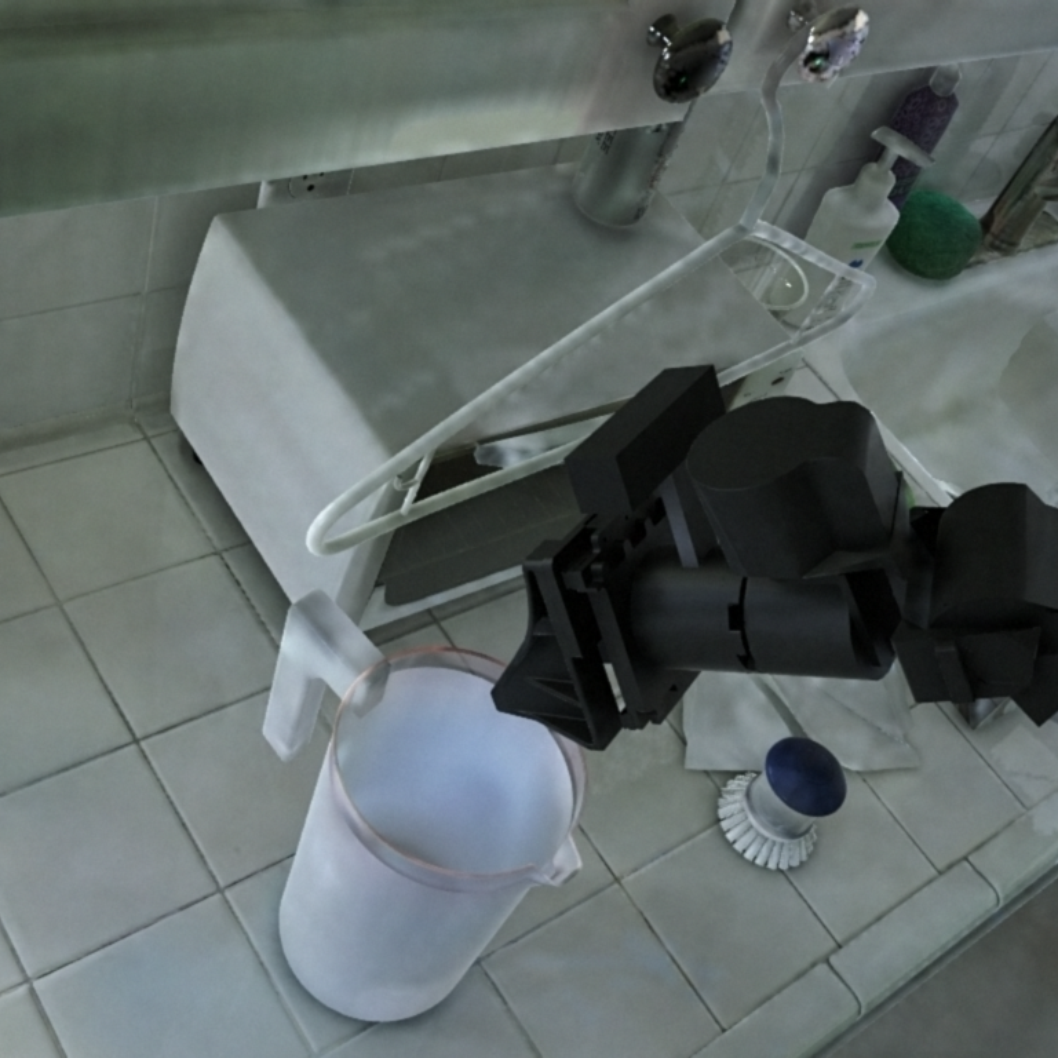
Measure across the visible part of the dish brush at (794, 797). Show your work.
Physical size ≈ 9.3 cm
Edges: (734, 847), (838, 762)
Size in pixels = sqrt((838 - 734)^2 + (847 - 762)^2) = 134 px
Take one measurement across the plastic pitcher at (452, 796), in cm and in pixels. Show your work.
Physical size ≈ 13.8 cm
Edges: (310, 808), (588, 785)
Size in pixels = sqrt((588 - 310)^2 + (808 - 785)^2) = 279 px
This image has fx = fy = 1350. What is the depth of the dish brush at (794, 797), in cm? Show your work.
Depth = focal length * physical size / size in pixels = 1350 * 9.3 / 134 = 93.7 cm
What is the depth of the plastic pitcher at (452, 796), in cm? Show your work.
Depth = focal length * physical size / size in pixels = 1350 * 13.8 / 279 = 66.8 cm
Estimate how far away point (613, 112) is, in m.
0.534
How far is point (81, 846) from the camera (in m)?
0.772
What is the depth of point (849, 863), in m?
0.943
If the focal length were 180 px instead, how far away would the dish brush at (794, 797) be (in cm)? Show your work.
Depth = focal length * physical size / size in pixels = 180 * 9.3 / 134 = 12.5 cm
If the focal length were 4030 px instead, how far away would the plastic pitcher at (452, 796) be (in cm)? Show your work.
Depth = focal length * physical size / size in pixels = 4030 * 13.8 / 279 = 199.3 cm
